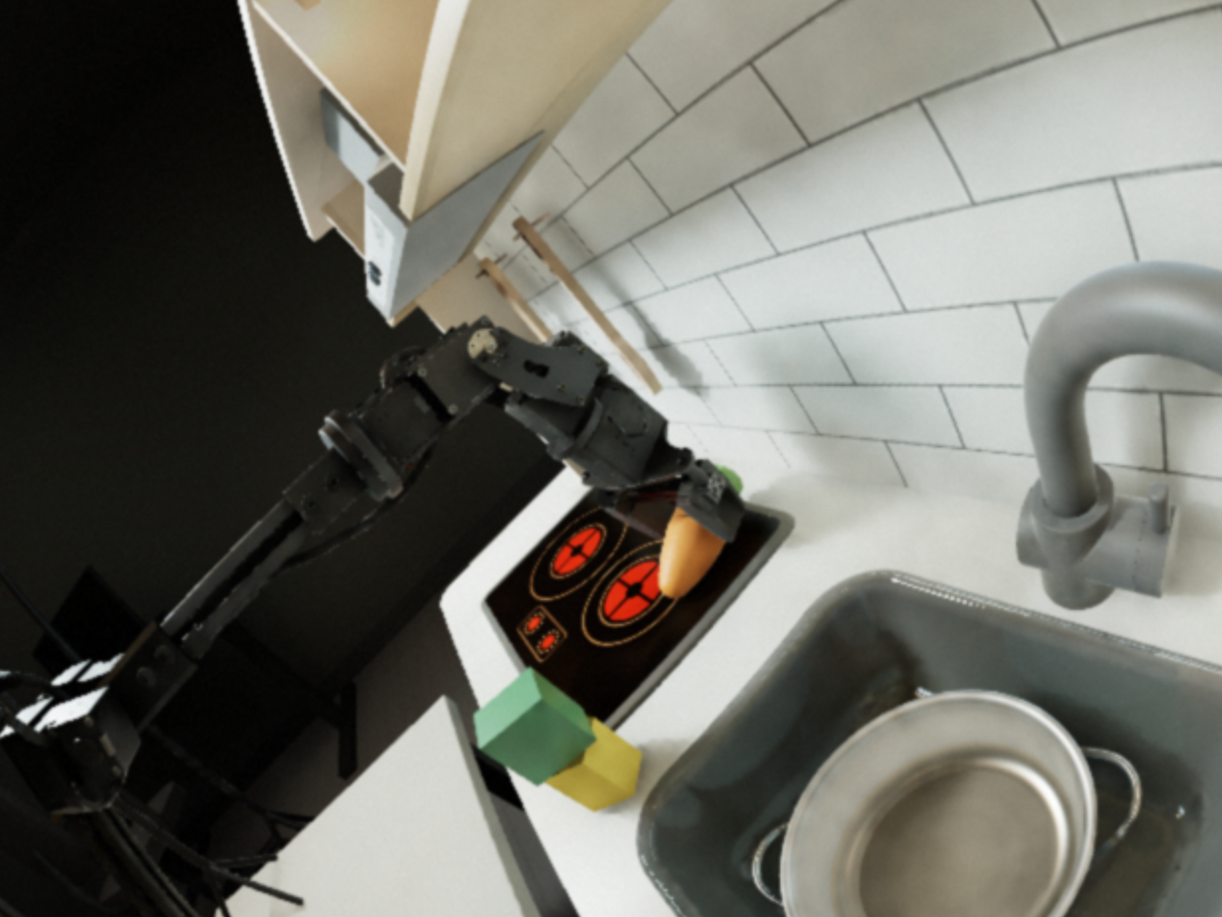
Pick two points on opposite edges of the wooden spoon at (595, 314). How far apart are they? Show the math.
True size ~ 14.8 cm
Endpoints: (516, 219), (659, 391)
Size in the image = sqrt((659 - 516)**2 + (391 - 219)**2) = 224 px
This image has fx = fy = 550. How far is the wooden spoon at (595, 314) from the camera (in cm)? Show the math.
Distance from the camera = focal length * true size / size in the image = 550 * 14.8 / 224 = 36.3 cm
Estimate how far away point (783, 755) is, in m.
0.237
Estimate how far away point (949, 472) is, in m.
0.233
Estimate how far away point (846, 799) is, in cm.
19.7
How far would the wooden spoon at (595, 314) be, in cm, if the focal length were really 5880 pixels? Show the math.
Distance from the camera = focal length * true size / size in the image = 5880 * 14.8 / 224 = 388.5 cm
